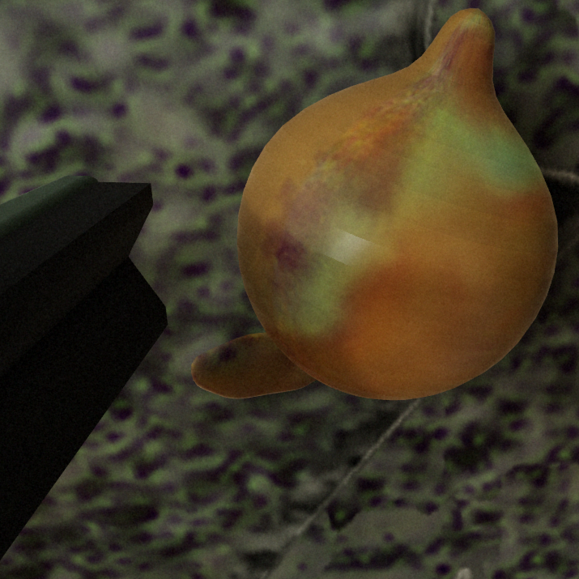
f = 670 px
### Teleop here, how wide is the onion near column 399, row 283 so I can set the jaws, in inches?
~1.8 in

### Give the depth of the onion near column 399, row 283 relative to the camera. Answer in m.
~0.085 m

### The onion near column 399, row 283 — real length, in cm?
~6.4 cm

